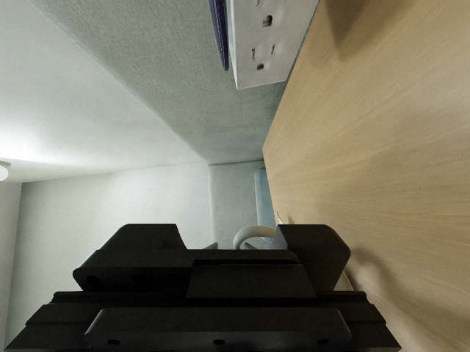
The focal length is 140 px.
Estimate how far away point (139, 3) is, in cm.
18.2
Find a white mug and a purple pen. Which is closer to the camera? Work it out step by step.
White mug: at (245, 233), depth ≈ 14.1 cm
Purple pen: at (219, 7), depth ≈ 7.8 cm
Depths: 7.8 < 14.1
Closer: purple pen
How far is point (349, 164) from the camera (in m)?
0.117
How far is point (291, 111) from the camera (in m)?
0.209
